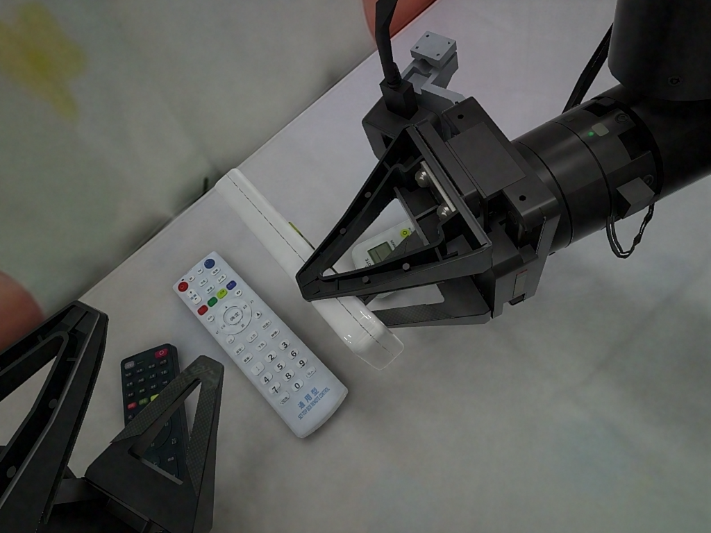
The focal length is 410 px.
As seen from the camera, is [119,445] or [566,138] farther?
[119,445]

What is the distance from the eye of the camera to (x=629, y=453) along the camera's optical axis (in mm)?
286

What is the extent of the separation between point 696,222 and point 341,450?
0.346m

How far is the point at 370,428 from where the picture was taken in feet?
1.034

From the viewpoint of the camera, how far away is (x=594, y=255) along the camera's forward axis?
0.346m

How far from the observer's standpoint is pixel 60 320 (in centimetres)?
13.8

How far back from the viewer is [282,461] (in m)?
0.314

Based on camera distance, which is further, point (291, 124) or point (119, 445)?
point (291, 124)

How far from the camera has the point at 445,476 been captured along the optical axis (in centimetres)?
29.5

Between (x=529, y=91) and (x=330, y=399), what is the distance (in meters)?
0.362

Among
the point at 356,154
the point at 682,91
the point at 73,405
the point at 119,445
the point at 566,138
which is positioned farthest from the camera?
the point at 356,154

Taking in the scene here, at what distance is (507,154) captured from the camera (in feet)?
0.505

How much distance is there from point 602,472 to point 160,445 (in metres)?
0.318

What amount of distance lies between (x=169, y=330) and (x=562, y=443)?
331 mm

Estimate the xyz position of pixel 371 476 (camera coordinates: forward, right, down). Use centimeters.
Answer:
(30.2, 1.1, 15.3)

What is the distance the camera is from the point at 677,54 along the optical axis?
0.457ft

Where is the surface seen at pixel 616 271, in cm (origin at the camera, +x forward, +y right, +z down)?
(33.8, 21.4, 0.4)

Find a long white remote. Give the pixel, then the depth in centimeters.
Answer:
(255, 330), 33.7 centimeters
